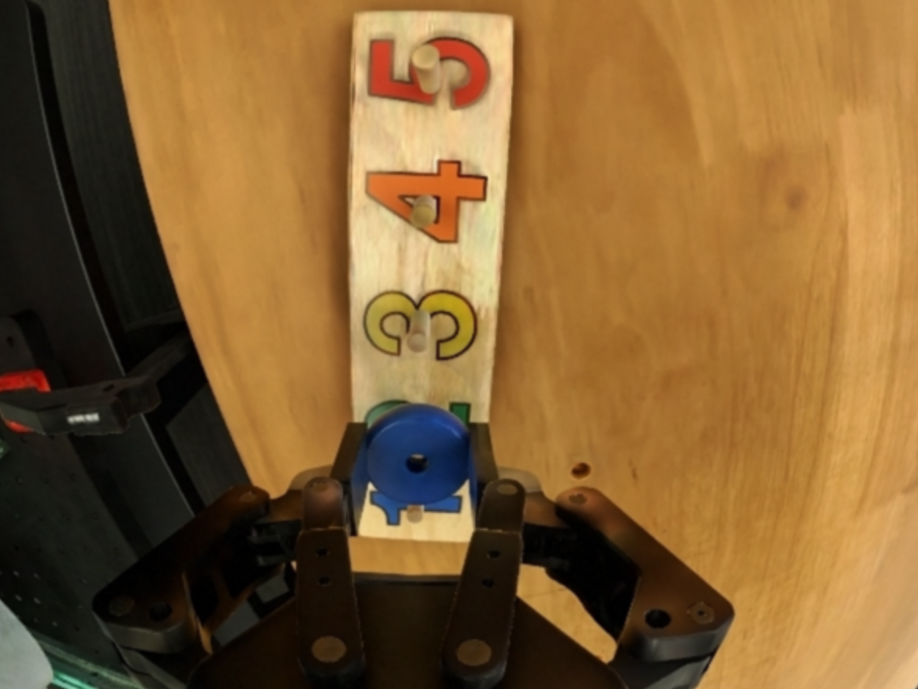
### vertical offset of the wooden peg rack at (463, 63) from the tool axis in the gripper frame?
130 mm up.

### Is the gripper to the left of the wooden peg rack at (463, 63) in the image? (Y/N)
Y.

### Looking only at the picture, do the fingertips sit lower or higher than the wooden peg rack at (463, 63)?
Lower.

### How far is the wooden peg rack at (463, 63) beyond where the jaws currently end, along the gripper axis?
20 mm.

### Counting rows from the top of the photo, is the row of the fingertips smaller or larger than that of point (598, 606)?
Smaller.

